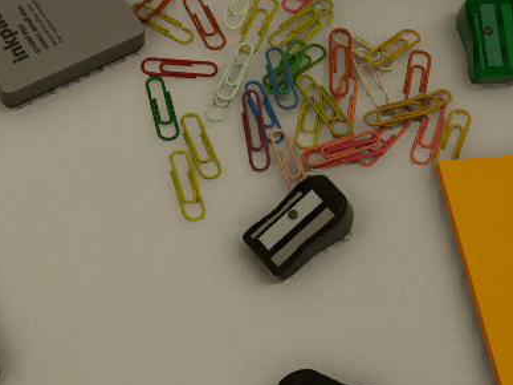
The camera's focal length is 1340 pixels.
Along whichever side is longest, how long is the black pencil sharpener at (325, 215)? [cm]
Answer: 3.4 cm
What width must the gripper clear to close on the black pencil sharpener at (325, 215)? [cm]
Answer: 2.1 cm
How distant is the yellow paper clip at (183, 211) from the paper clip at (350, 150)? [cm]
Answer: 6.3 cm
